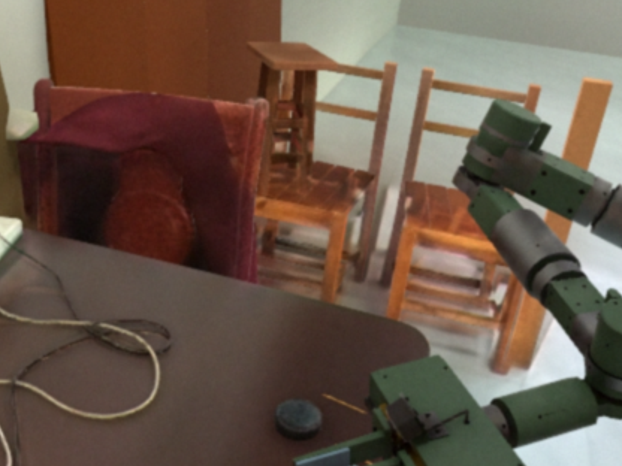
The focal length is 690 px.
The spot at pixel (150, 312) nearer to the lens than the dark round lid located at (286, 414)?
No
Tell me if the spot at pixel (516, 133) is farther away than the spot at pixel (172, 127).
No
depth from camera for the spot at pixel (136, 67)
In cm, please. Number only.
190.8
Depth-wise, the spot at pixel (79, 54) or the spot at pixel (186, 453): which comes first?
spot at pixel (186, 453)
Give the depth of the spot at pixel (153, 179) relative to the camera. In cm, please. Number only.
127.0
